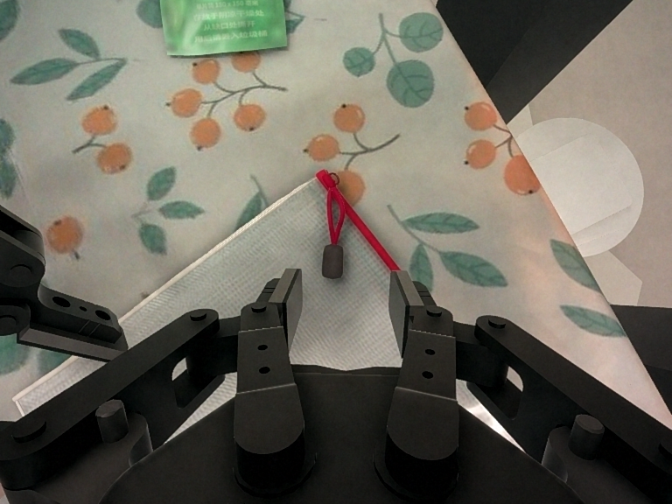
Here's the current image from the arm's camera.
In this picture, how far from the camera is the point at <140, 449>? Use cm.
7.4 cm or so.
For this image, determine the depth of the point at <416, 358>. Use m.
The camera is 0.081 m from the point at <416, 358>.
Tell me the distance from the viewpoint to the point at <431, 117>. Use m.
Its depth is about 0.229 m.
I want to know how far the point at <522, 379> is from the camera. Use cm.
8.9 cm.
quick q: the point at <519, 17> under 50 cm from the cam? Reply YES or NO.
YES
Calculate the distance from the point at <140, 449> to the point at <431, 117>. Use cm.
They're about 23.1 cm apart.
